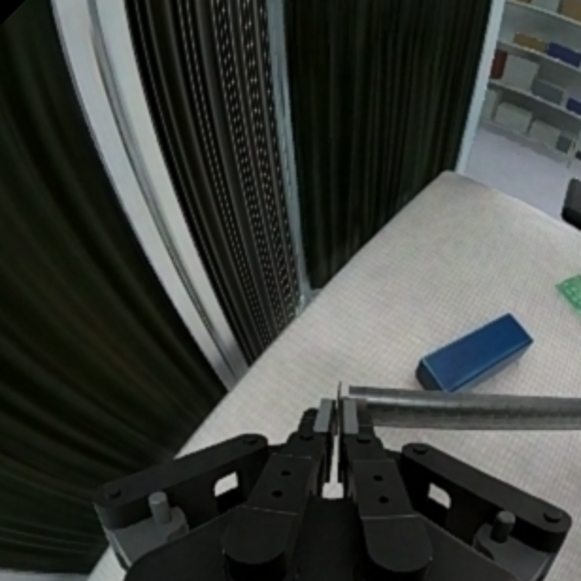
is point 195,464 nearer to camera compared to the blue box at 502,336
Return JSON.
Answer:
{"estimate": true}
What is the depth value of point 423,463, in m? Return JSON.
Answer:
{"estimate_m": 0.084}
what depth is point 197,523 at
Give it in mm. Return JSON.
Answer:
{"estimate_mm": 79}
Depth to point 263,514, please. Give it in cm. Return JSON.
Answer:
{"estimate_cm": 5.6}
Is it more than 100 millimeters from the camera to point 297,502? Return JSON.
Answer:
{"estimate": false}
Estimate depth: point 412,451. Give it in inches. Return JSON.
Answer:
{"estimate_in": 3.6}
